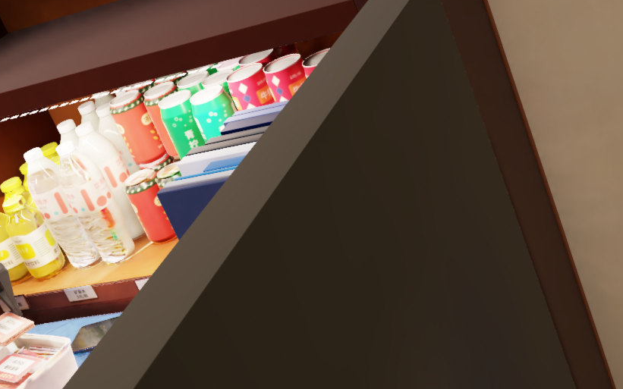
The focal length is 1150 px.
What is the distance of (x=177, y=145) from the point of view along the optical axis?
73.28 inches

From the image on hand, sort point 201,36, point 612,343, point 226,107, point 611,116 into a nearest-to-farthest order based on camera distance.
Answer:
point 201,36, point 226,107, point 611,116, point 612,343

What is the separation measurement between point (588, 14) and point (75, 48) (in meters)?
0.831

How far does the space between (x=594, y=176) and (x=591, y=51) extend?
23.5 cm

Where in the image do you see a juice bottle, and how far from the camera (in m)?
(43, 249), 2.017 m

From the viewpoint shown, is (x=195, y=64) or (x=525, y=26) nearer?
(x=195, y=64)

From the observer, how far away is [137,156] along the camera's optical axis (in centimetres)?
199.3

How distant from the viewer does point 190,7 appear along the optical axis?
1.830m

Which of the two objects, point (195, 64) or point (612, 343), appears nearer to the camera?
point (195, 64)

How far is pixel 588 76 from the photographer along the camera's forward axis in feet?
6.238

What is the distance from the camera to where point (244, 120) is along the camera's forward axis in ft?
5.202

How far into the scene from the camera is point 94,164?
193.4 centimetres

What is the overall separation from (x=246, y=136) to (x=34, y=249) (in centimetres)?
64.7

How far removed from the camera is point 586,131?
195.4 cm

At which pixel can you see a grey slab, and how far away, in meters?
(249, 140), 1.505 meters

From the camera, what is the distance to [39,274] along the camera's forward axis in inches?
79.99

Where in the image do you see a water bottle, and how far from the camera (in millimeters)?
[82, 180], 1913 millimeters

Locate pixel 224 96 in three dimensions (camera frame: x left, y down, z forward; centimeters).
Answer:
(13.5, -15.3, 180.1)

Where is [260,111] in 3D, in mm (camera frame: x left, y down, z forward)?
(70, -114, 1591)

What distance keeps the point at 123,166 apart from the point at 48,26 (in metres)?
0.338
